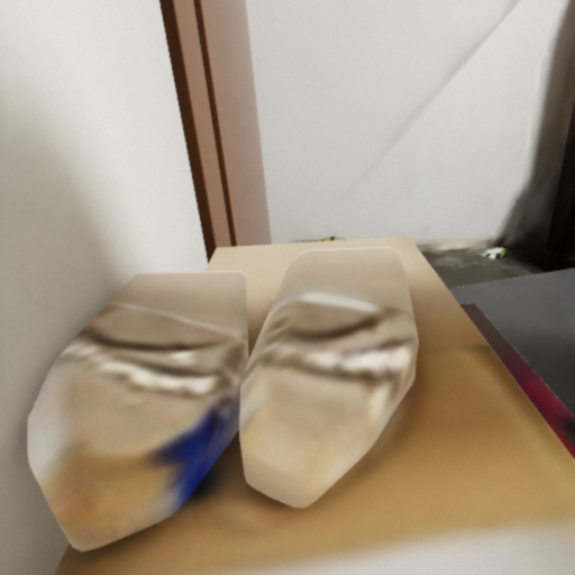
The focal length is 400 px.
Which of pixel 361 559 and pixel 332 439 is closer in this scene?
pixel 361 559

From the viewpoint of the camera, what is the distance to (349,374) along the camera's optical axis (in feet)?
0.601

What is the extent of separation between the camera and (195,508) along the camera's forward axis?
0.529 ft

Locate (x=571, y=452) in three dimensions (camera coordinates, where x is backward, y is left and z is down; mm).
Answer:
(-229, -161, 93)

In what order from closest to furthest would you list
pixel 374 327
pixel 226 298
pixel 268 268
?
pixel 374 327 → pixel 226 298 → pixel 268 268

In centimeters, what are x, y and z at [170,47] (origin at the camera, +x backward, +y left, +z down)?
(-38.3, 11.1, -22.7)

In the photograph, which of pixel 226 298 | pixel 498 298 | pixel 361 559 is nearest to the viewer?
pixel 361 559

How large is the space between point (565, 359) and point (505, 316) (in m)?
0.106

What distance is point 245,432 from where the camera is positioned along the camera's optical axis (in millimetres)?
160

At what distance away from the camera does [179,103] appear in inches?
15.92

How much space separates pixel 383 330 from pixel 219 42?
0.495m

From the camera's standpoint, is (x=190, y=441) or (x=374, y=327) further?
(x=374, y=327)

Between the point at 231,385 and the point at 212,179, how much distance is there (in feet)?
1.104

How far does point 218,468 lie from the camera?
17.7 cm

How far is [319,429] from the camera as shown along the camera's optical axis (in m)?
0.158

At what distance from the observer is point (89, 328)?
201 mm

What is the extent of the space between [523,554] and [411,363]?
3.54 inches

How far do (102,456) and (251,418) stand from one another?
55 mm

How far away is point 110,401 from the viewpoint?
162mm

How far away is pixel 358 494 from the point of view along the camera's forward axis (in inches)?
6.27

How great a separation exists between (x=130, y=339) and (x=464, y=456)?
0.161 metres

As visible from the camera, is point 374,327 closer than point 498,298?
Yes

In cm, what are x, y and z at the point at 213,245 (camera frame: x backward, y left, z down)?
(-47.1, 8.6, -4.9)
